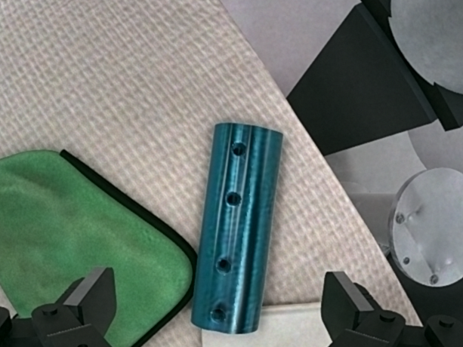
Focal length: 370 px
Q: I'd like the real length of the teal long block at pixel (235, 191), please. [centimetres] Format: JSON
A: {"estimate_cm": 17.1}
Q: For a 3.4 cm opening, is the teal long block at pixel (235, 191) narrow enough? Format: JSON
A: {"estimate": false}
